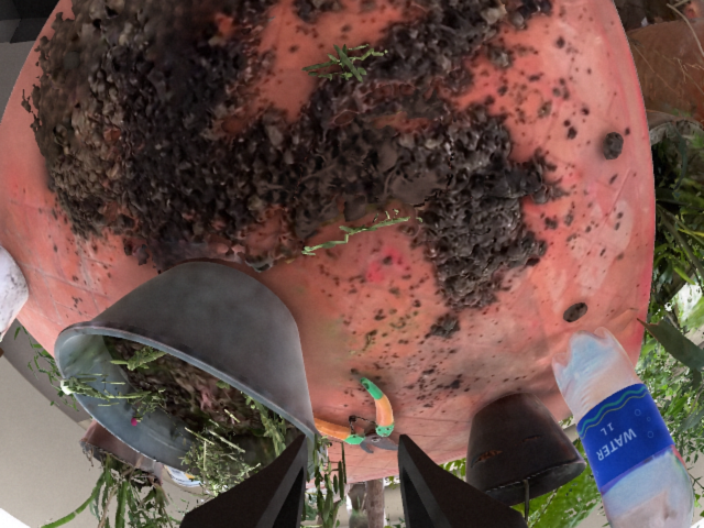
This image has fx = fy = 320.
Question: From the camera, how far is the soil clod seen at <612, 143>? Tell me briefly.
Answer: It's about 16.4 cm away.

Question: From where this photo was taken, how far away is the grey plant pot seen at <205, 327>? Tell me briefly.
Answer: Looks like 16.1 cm.

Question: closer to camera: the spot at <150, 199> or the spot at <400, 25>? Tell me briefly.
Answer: Should be the spot at <400, 25>.

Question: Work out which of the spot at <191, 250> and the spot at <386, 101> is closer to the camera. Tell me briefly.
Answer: I'd say the spot at <386, 101>.

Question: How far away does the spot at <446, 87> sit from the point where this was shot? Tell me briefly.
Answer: Approximately 16.8 cm.

